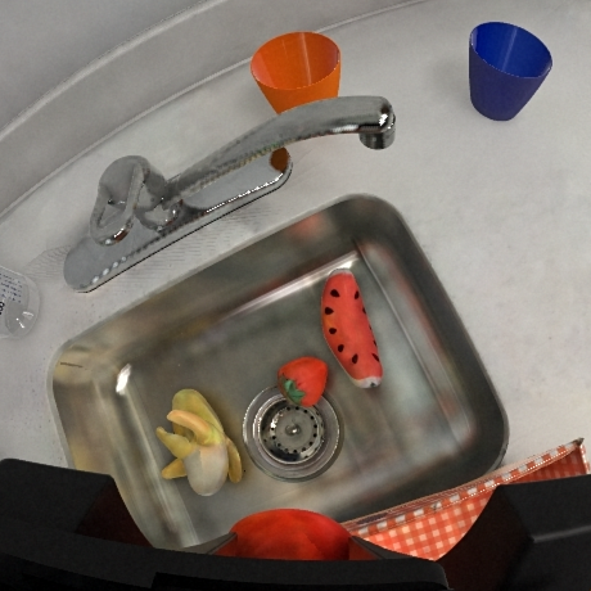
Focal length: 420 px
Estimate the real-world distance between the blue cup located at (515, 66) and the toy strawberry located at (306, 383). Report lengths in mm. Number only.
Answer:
396
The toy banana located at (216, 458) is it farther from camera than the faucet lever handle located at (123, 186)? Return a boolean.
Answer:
True
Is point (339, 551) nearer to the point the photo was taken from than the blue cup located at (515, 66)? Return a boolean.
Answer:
True
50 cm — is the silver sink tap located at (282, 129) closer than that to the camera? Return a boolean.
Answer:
True
